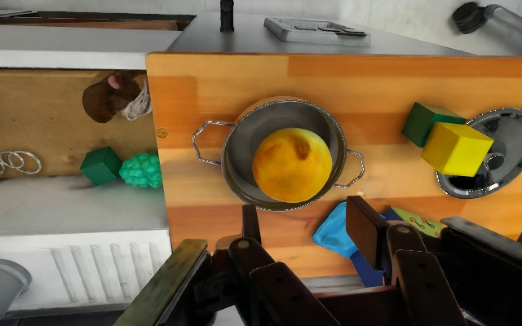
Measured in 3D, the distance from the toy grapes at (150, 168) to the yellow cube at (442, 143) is 281 millimeters.
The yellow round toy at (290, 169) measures 57 millimeters across.
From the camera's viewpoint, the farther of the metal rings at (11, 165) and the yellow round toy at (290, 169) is the metal rings.
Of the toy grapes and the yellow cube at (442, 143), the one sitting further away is the toy grapes.
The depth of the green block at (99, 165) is 338 millimeters.
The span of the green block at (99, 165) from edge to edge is 46 millimeters.
